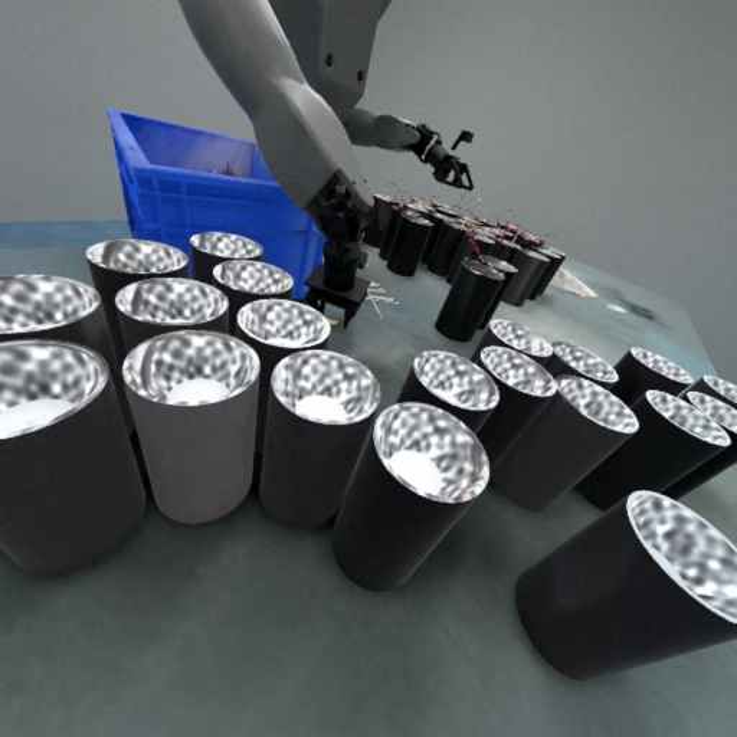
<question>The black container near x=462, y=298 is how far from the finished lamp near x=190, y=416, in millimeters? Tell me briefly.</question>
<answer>588 millimetres or so.</answer>
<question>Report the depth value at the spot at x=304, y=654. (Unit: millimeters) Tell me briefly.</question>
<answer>Looks like 243 millimetres.</answer>
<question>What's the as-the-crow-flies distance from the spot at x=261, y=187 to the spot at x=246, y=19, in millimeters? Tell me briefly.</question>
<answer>Straight line: 177 millimetres.</answer>
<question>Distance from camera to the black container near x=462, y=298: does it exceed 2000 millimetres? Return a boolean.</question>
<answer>false</answer>
